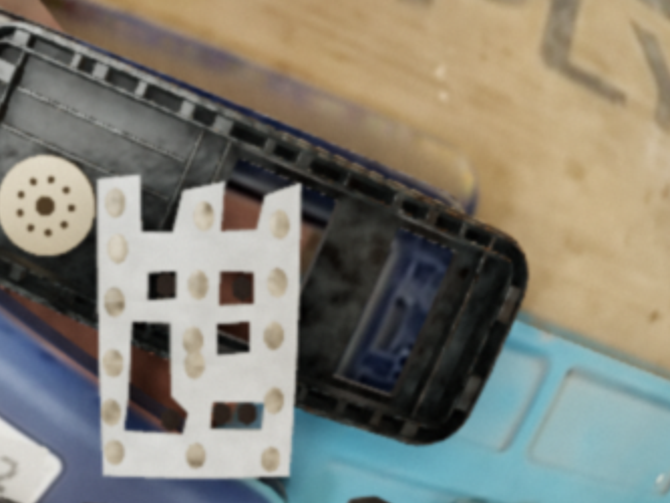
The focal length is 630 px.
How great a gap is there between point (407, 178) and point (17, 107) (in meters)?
0.073

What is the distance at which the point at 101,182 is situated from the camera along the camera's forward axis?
3.78 inches

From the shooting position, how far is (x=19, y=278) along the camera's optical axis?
0.096m

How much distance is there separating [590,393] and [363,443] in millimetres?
58

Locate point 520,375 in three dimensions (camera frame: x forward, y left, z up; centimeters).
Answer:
(14.0, -4.3, -2.9)

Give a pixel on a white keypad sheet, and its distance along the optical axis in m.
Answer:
[153,455], 0.100 m

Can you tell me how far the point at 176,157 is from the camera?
10.1cm

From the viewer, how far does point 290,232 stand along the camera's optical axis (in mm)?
105

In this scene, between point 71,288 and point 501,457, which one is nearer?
point 71,288

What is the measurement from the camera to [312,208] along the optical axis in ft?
0.377

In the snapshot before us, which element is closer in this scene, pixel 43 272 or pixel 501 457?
pixel 43 272

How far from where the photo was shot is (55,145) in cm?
9.8

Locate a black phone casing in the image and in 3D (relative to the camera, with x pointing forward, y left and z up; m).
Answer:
[5,196], at (0.095, 0.055, 0.008)

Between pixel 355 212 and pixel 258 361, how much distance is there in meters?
0.031

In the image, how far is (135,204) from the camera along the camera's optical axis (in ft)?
0.320

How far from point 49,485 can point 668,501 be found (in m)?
0.163

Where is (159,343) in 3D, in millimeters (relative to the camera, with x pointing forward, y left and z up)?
(105, 29, -16)

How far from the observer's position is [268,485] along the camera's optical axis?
4.74 inches
